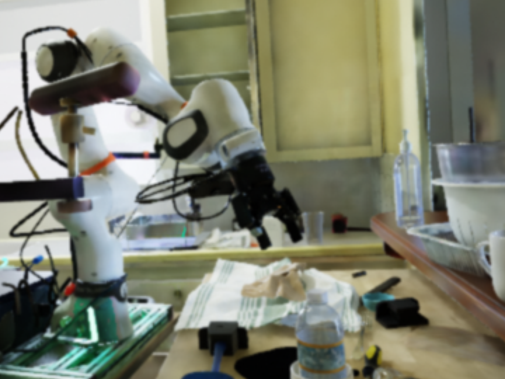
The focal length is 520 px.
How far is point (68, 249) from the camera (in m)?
2.387
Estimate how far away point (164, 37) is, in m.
2.323
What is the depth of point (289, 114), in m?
2.254
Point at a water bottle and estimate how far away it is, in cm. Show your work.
Position in the image: (324, 338)
Endpoints: (297, 343), (343, 340)
Size in pixels = √((343 - 297)² + (343 - 340)²) = 46 px
Real size ≈ 6.0 cm
Distance from the camera = focal length · real size / size in pixels = 520 · 6.0 / 46 = 67.8 cm
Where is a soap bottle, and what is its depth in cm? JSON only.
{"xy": [410, 170], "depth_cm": 138.9}
